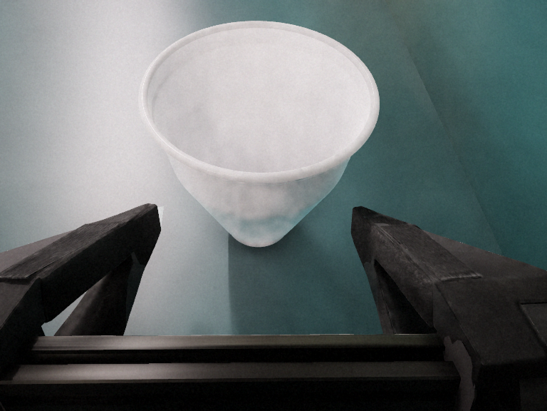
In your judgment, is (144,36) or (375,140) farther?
(144,36)

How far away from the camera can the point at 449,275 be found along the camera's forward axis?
3.44 inches

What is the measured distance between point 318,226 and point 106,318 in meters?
0.11

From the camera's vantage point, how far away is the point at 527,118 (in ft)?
0.87

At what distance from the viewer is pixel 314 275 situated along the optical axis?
0.647 ft

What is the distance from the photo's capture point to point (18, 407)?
8.0cm

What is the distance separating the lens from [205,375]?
78 mm

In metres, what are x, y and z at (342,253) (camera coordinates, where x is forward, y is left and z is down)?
(0.204, -0.032, 0.022)

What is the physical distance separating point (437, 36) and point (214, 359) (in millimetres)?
300

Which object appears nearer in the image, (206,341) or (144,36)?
(206,341)

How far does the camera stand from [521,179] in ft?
0.77

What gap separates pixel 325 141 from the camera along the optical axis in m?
0.19

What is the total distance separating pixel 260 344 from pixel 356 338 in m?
0.02

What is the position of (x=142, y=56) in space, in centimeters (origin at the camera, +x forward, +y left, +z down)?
(28.6, 8.4, -9.5)

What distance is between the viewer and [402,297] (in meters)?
0.13

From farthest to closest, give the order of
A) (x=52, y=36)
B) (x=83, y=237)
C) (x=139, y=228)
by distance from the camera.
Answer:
1. (x=52, y=36)
2. (x=139, y=228)
3. (x=83, y=237)

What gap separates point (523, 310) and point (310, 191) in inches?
3.04

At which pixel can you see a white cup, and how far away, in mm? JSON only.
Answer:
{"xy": [281, 118], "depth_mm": 197}
